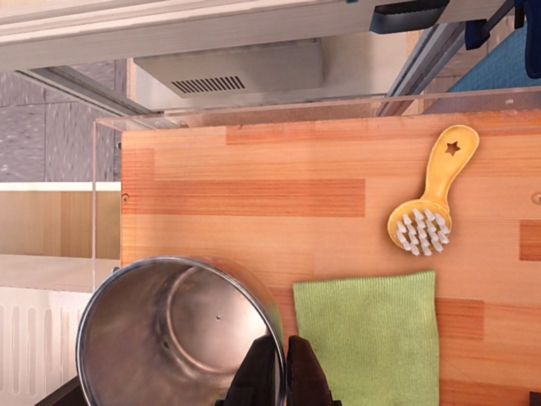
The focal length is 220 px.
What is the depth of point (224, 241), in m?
0.186
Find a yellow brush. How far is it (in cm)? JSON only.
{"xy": [434, 227], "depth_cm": 13.6}
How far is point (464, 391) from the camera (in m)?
0.160
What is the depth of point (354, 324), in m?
0.165
